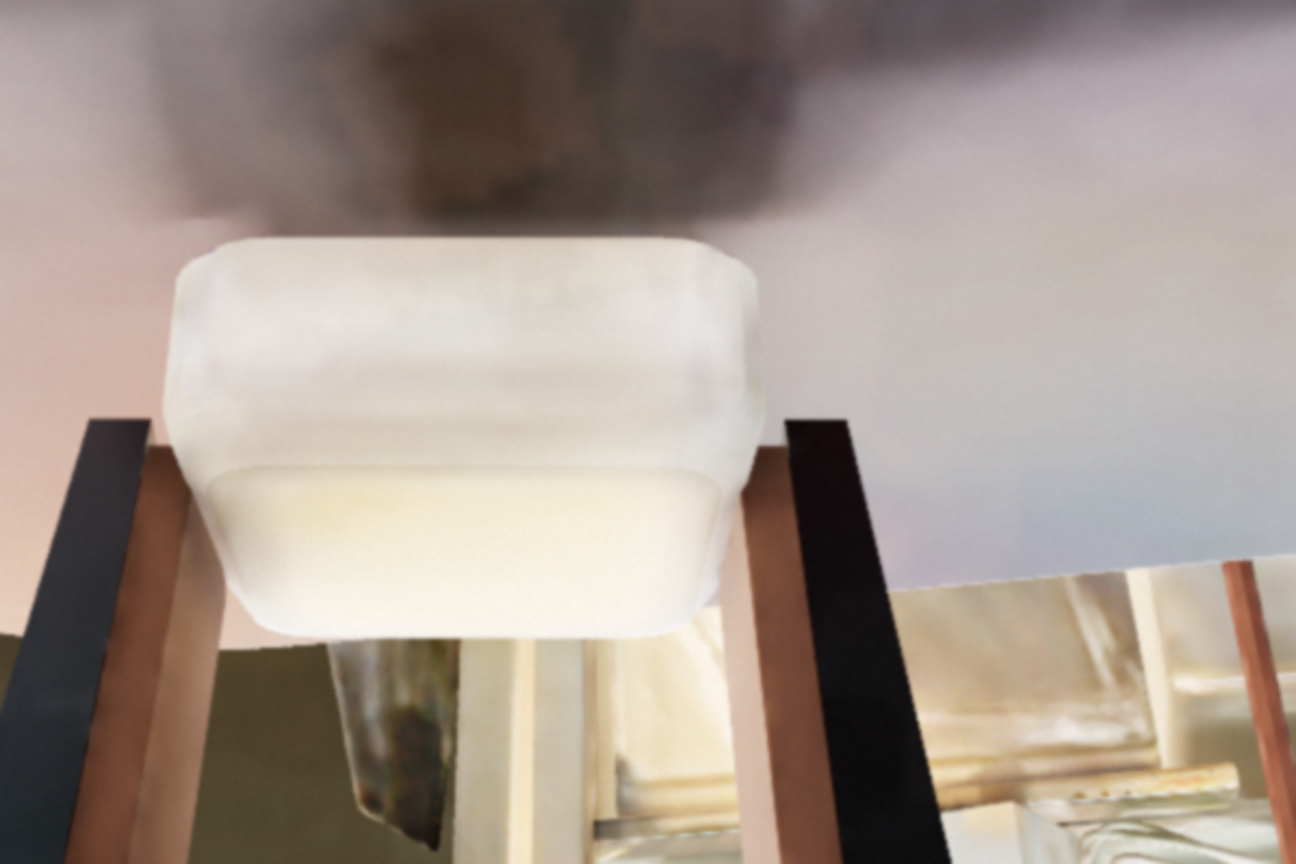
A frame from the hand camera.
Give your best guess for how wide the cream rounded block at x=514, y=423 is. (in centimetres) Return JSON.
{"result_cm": 3.2}
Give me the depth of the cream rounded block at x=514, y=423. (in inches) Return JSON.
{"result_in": 3.9}
